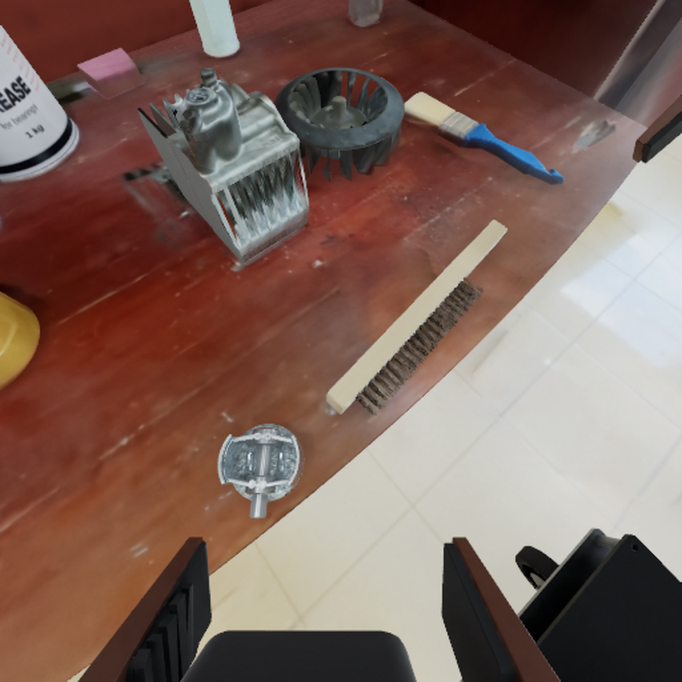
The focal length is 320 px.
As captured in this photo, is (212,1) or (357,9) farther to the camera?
(357,9)

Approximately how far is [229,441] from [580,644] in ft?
2.440

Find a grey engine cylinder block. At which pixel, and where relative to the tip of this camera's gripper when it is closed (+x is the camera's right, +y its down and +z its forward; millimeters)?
(240, 153), offset (-67, -207, 127)

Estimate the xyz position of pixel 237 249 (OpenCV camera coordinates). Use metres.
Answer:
(-0.088, -0.078, 0.274)

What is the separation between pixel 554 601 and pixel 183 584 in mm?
864

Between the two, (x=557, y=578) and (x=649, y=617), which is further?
(x=557, y=578)

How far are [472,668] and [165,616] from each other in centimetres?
7.4

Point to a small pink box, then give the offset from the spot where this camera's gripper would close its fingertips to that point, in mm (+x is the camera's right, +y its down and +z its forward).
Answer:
(121, 69), offset (-265, -407, 293)

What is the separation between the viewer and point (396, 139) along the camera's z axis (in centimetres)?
34.7

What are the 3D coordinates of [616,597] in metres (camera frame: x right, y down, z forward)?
(0.492, 0.459, 0.574)

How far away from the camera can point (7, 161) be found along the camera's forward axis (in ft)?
1.071

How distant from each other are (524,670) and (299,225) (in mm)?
311

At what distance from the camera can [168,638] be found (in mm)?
73

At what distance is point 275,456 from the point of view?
8.61 inches

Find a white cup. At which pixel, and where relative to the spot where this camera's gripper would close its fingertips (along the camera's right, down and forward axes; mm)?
(208,24), offset (-165, -479, 310)

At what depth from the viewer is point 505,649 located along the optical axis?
0.068m

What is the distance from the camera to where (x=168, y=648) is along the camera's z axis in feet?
0.241

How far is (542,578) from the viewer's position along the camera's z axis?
792 millimetres

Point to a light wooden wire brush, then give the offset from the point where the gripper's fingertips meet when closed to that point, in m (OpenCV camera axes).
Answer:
[385,345], offset (0.037, -0.071, 0.135)

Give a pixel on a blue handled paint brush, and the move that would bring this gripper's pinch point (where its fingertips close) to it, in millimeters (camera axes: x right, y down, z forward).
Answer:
(453,127), offset (132, -317, 263)

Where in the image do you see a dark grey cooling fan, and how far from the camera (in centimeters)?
[307,113], 34.0 centimeters

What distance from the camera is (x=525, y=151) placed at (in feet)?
1.151

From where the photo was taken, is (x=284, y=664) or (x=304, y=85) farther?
(x=304, y=85)
